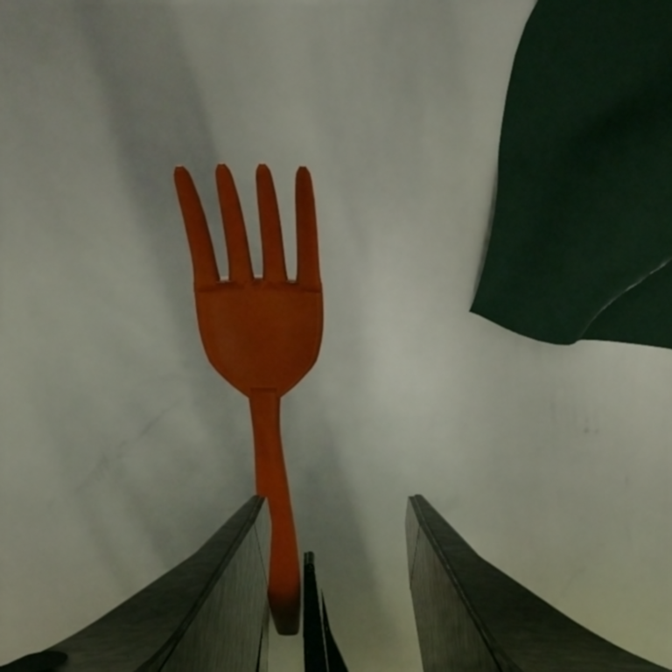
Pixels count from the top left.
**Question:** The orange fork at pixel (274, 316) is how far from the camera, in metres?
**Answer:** Around 0.144m.

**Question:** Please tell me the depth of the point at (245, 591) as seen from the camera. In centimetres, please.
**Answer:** The point at (245, 591) sits about 11.5cm away.

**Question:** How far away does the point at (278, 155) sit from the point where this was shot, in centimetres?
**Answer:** About 19.5cm.

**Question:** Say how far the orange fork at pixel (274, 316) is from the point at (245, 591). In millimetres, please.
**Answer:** approx 56mm

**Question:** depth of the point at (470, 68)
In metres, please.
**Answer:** 0.185m.

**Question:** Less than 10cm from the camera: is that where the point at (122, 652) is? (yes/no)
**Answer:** yes

